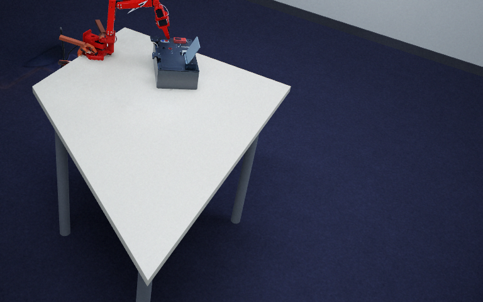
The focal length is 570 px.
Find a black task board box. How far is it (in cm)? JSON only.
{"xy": [173, 52], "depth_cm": 222.1}
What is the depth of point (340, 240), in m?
2.713
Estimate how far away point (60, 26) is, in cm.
391.2
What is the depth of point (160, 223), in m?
1.608
